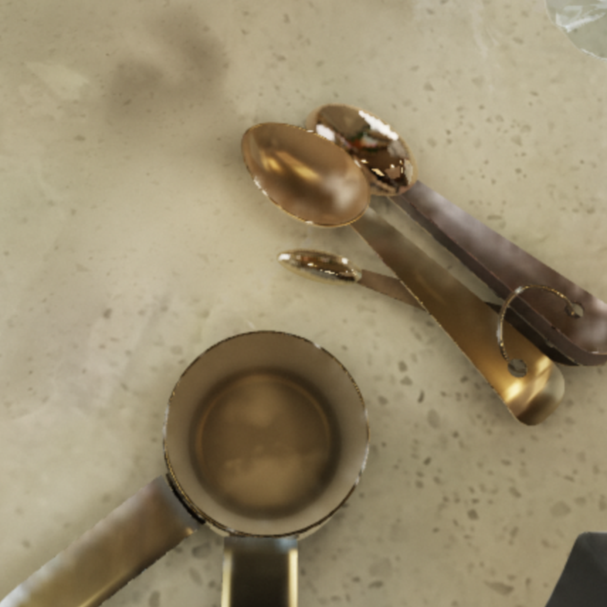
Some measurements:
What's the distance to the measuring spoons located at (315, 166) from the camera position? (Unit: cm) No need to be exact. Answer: 24
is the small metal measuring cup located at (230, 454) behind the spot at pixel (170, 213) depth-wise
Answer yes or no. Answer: No
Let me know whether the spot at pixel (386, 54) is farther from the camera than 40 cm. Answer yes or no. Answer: No
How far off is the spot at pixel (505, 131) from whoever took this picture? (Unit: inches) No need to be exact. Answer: 10
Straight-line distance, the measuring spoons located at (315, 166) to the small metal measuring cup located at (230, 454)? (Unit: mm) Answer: 111
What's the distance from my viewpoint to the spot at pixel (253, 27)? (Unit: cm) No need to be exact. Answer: 28
